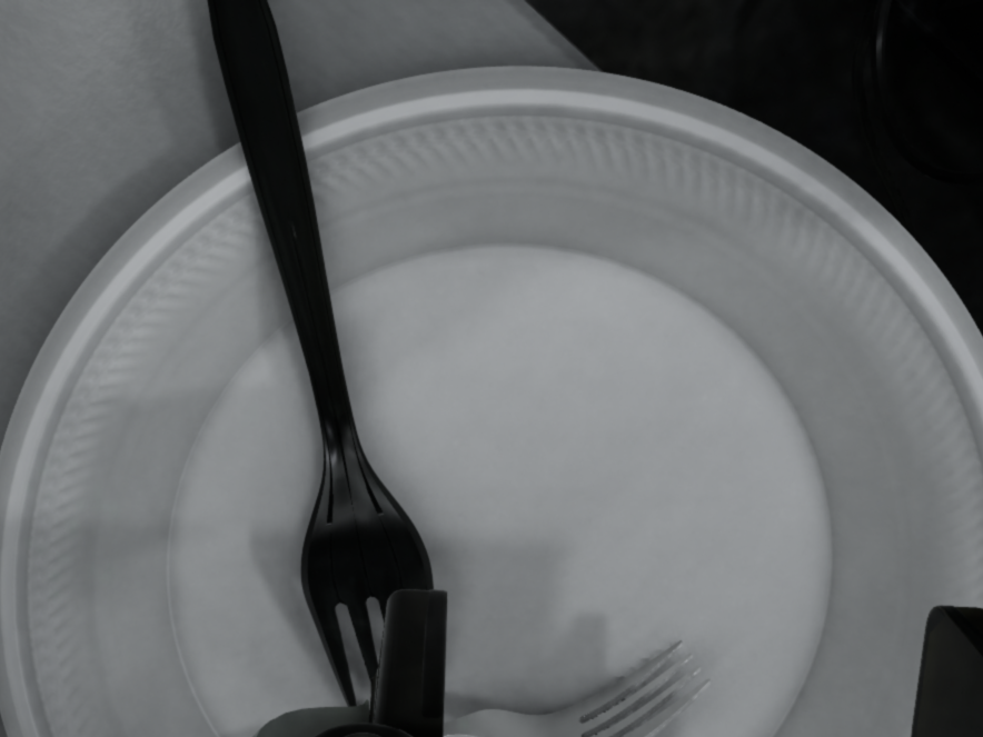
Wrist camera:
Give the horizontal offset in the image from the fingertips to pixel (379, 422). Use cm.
left: 4.7
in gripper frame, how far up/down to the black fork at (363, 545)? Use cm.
down: 2.9
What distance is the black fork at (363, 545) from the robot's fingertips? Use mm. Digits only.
123
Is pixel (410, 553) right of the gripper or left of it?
left
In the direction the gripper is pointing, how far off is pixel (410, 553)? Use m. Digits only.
0.110
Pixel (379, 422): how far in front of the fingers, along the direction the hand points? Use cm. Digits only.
13.4
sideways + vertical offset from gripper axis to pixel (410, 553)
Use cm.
left: 3.9, down: 3.1
